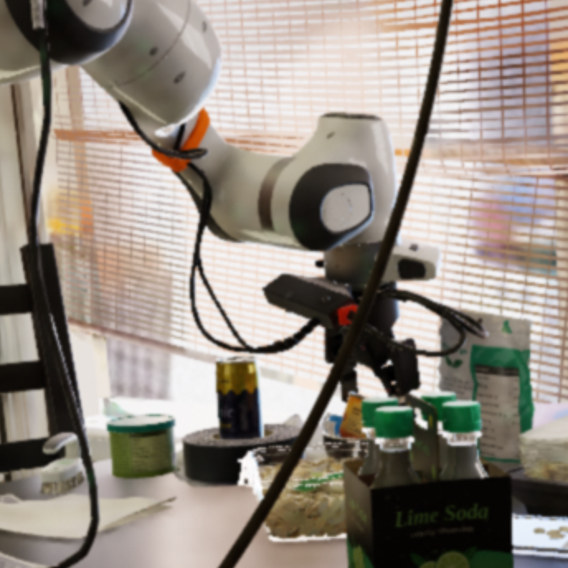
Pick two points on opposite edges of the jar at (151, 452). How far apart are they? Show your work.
True size ≈ 8.1 cm
Endpoints: (110, 456), (174, 451)
Size in pixels = √((174 − 110)² + (456 − 451)²) = 64 px
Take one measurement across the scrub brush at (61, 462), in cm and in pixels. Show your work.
True size ≈ 7.6 cm
Endpoints: (61, 433), (61, 493)
Size in pixels = 493 − 433 = 60 px
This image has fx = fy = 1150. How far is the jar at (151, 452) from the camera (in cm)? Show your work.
Depth = focal length × true size ÷ size in pixels = 1150 × 8.1 ÷ 64 = 145.5 cm
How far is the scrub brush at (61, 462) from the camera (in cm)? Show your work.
Depth = focal length × true size ÷ size in pixels = 1150 × 7.6 ÷ 60 = 145.7 cm
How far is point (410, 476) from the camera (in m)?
0.872
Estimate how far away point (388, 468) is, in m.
0.871
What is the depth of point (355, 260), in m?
1.238
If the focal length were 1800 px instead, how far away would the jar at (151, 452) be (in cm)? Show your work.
Depth = focal length × true size ÷ size in pixels = 1800 × 8.1 ÷ 64 = 227.8 cm
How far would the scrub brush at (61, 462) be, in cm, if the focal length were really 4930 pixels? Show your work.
Depth = focal length × true size ÷ size in pixels = 4930 × 7.6 ÷ 60 = 624.5 cm
